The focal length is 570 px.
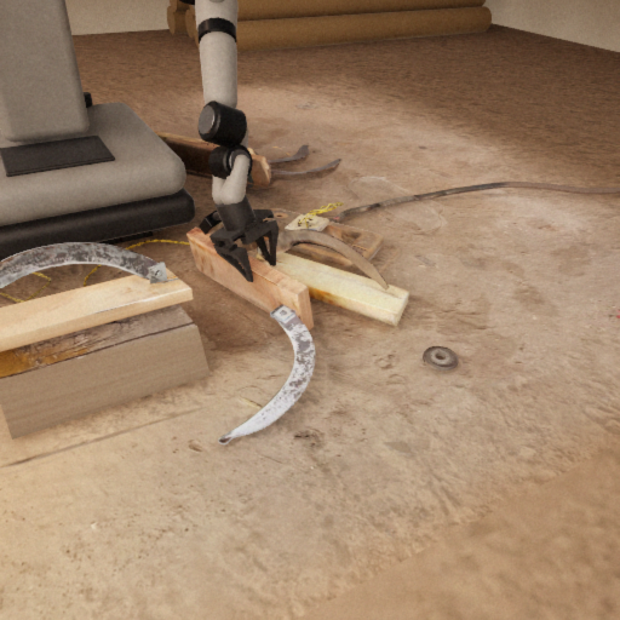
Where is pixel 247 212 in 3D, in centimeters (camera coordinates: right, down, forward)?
(-10.4, -16.3, 95.6)

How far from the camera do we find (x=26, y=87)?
110.8 centimetres

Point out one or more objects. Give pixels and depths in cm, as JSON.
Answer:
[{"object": "wooden block", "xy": [49, 390], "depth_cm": 80.0}, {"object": "reddish board", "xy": [292, 303], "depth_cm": 98.0}, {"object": "pale board", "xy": [147, 276], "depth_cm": 89.6}, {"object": "power cable", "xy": [507, 185], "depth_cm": 150.9}]

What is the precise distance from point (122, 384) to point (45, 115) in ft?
2.093

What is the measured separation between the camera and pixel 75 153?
1.147m

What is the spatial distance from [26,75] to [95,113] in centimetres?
28.9

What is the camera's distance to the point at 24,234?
1087mm

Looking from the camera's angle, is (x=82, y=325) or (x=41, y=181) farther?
(x=41, y=181)

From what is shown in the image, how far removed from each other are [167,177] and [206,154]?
393mm

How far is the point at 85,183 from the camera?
3.613 feet

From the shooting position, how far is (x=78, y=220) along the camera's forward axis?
1.127 m

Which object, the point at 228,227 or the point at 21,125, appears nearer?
the point at 228,227

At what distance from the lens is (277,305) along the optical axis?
1.022m

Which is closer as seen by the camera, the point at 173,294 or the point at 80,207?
the point at 173,294

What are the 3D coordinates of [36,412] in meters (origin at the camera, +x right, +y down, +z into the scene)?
(-0.384, 0.144, 0.804)

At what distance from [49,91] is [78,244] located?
0.494 meters

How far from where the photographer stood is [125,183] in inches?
44.72

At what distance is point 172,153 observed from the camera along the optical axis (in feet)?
3.918
